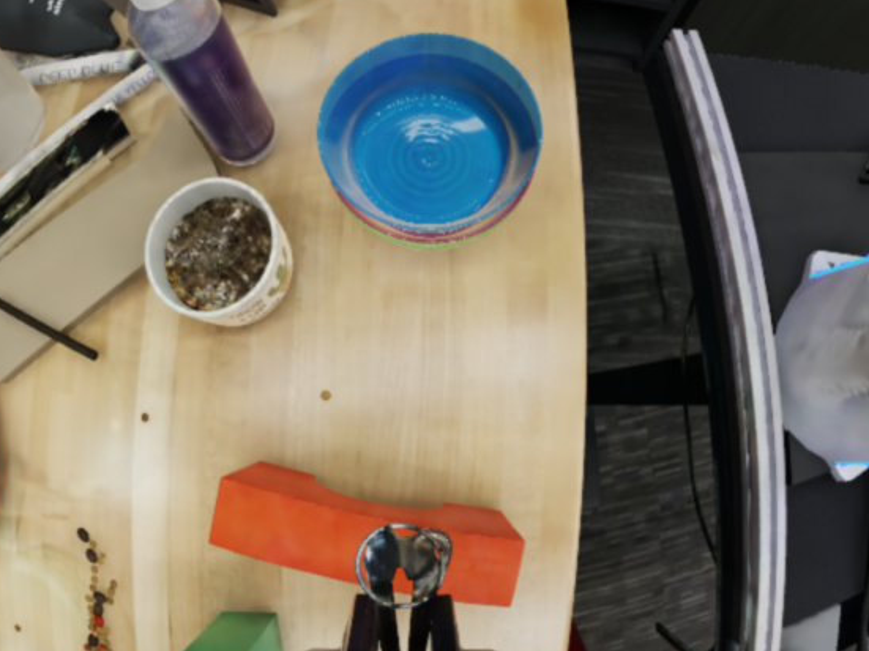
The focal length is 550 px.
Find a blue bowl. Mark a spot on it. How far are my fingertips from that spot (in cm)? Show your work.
Where the fingertips would meet: at (405, 619), depth: about 14.5 cm
Blue bowl: at (398, 111), depth: about 32.9 cm
Ahead = object depth - fingertip depth = 32.9 - 14.5 = 18.4 cm
Right of the fingertips: about -0.8 cm
Down from the fingertips: about -20.3 cm
Distance = sqrt(ahead^2 + right^2 + down^2) = sqrt(18.4^2 + (-0.8)^2 + (-20.3)^2) = 27.4 cm
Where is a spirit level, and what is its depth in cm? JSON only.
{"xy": [63, 175], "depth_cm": 34.0}
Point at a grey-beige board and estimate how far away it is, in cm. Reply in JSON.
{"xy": [104, 260], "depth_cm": 32.9}
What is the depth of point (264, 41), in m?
0.385
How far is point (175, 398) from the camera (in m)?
0.320
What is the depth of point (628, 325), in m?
1.310
